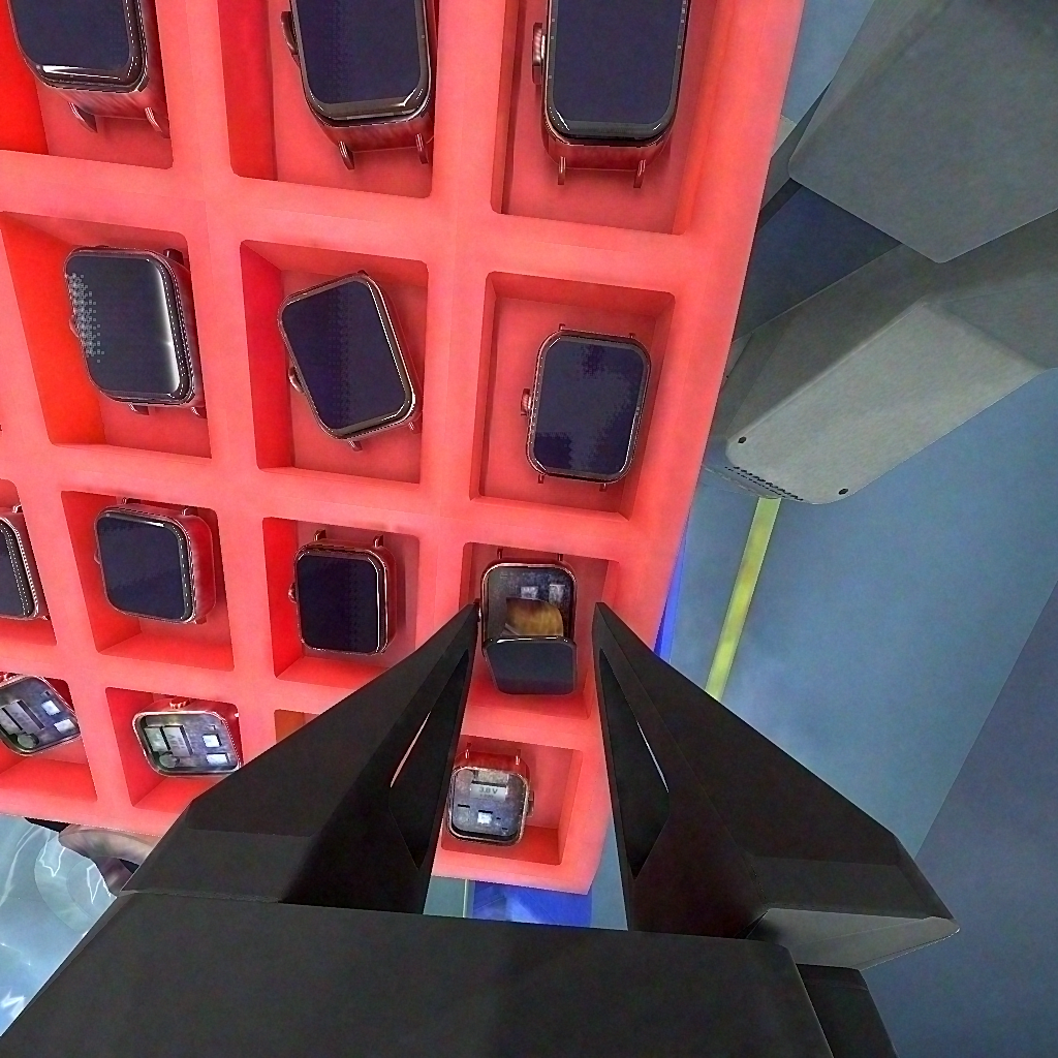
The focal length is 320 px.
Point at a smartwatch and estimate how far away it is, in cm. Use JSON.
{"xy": [596, 74], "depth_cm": 7.9}
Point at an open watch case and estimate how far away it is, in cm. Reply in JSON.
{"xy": [479, 813], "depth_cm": 14.4}
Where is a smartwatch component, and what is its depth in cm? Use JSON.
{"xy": [532, 630], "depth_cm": 10.9}
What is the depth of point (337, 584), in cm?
11.6
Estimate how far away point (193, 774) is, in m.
0.142
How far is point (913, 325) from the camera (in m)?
0.349
